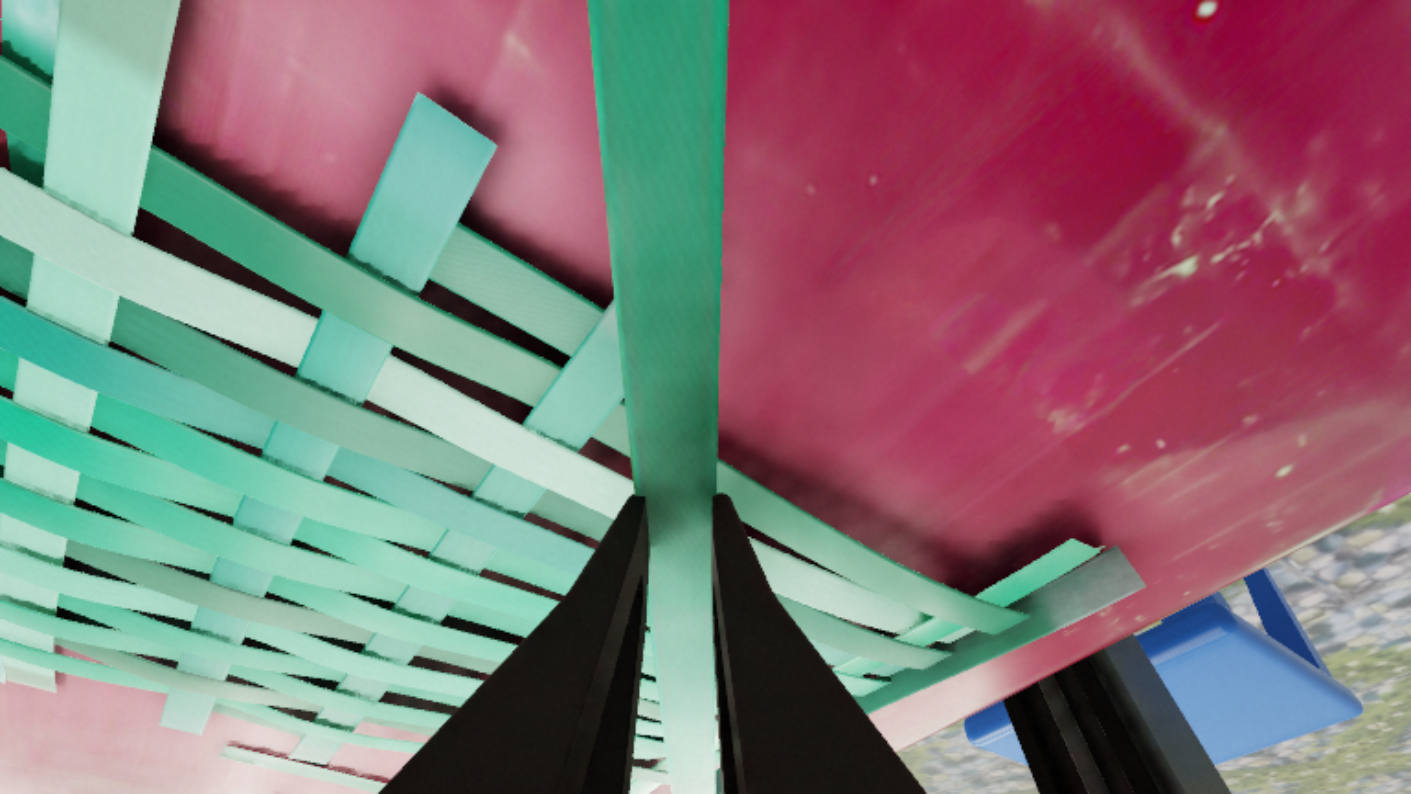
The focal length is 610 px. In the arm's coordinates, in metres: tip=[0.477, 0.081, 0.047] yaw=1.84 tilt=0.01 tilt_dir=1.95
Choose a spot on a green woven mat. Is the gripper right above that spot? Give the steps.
Green woven mat: pixel (56, 353)
Spot straight below the gripper: (683, 385)
Offset right in the image: about -0.143 m
Offset up in the image: about 0.017 m
Image right, in the arm's axes = (cos(yaw), sin(yaw)) = (cos(1.84), sin(1.84)) = (-0.266, 0.964)
Image up, in the arm's axes = (-sin(yaw), cos(yaw)) = (-0.964, -0.266)
Move = offset right * image right + offset up * image up = -0.143 * (-0.266, 0.964) + 0.017 * (-0.964, -0.266) = (0.022, -0.142) m
Goal = tip + move = (0.477, 0.081) + (0.022, -0.142) = (0.499, -0.061) m
Distance to move = sqrt(0.022^2 + (-0.142)^2) = 0.144 m
Lined up (within 0.02 m)? 0.144 >= 0.02, so no
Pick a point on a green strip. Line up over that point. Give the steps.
Green strip: pixel (259, 756)
Spot straight below the gripper: (683, 385)
Offset right in the image: about -0.204 m
Offset up in the image: about -0.214 m
Image right, in the arm's axes = (cos(yaw), sin(yaw)) = (cos(1.84), sin(1.84)) = (-0.266, 0.964)
Image up, in the arm's axes = (-sin(yaw), cos(yaw)) = (-0.964, -0.266)
Move = offset right * image right + offset up * image up = -0.204 * (-0.266, 0.964) + (-0.214) * (-0.964, -0.266) = (0.261, -0.140) m
Goal = tip + move = (0.477, 0.081) + (0.261, -0.140) = (0.738, -0.059) m
Distance to move = sqrt(0.261^2 + (-0.140)^2) = 0.296 m
Lined up before moving (within 0.02 m)? 0.296 >= 0.02, so no
